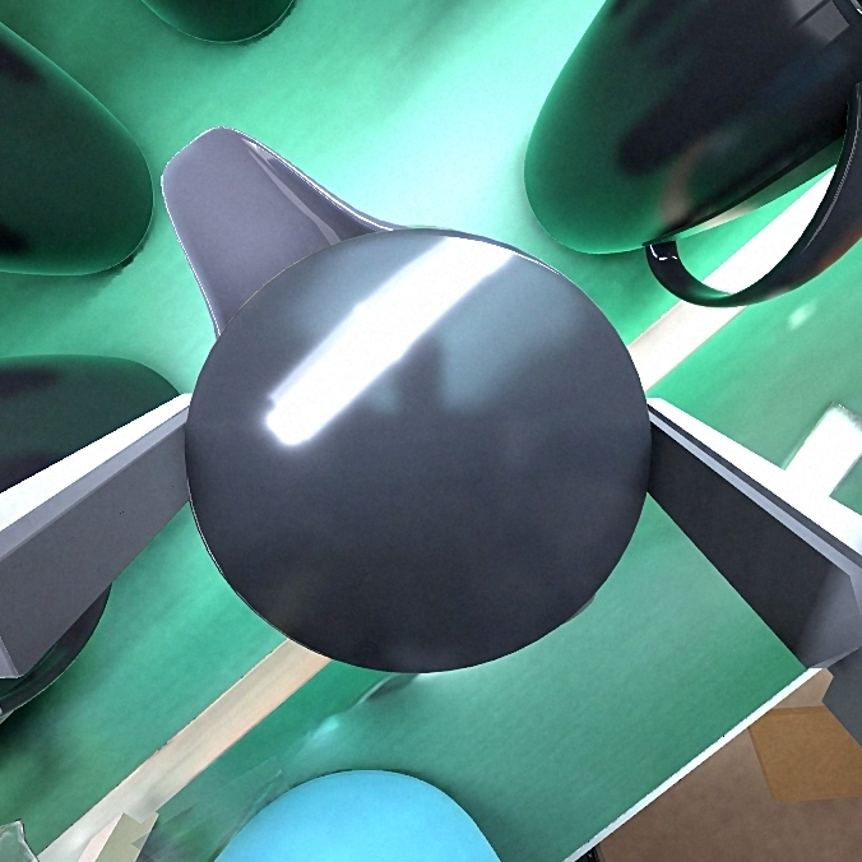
Input: Estimate the lid @ (334,478)'s real width, not how big it looks in the image. Use mm.
Output: 76 millimeters
Input: Estimate the distance from the camera to the lid @ (334,478). Use mm.
Output: 64 millimeters
